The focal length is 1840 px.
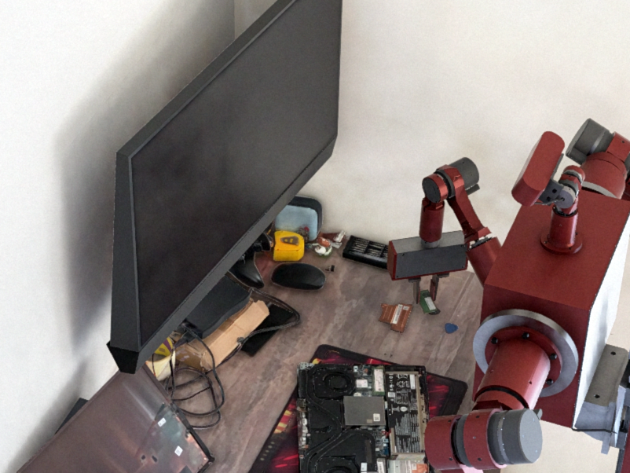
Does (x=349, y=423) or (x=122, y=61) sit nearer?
(x=122, y=61)

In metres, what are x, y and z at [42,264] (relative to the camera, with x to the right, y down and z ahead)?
(-0.463, 0.047, 3.141)

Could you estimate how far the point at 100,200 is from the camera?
3.313 meters

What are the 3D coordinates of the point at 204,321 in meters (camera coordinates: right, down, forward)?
(-0.220, 0.170, 3.680)

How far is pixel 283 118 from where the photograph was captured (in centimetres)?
354.0

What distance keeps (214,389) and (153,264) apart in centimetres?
48.1

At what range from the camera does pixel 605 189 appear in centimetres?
323.9

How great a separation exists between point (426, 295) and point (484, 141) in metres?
0.349

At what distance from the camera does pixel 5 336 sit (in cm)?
307.0

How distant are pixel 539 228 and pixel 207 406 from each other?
832 mm

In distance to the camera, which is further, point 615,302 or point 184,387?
point 184,387

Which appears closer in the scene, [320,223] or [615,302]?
[615,302]

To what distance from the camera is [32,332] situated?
124.88 inches

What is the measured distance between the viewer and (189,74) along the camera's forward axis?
3.586m

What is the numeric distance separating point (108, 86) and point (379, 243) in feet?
3.081

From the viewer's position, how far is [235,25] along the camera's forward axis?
148.07 inches

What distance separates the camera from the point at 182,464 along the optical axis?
3.441m
